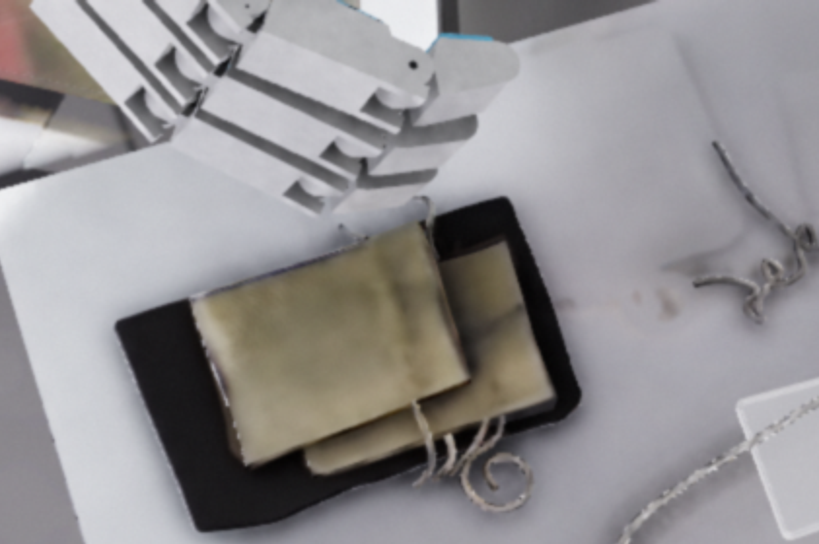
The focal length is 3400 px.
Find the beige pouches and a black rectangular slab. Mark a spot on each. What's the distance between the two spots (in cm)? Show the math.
Beige pouches: at (304, 331), depth: about 117.6 cm
Black rectangular slab: at (197, 445), depth: about 117.4 cm
Offset across the image: about 5.4 cm
Depth offset = 117.6 - 117.4 = 0.2 cm
Total distance = sqrt(offset across the image^2 + depth offset^2) = sqrt(5.4^2 + 0.2^2) = 5.4 cm
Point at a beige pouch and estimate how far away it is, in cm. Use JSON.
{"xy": [483, 276], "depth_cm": 118.7}
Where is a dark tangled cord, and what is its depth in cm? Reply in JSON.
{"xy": [802, 269], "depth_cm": 119.4}
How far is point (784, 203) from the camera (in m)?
1.21
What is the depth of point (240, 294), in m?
1.19
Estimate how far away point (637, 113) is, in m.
1.23
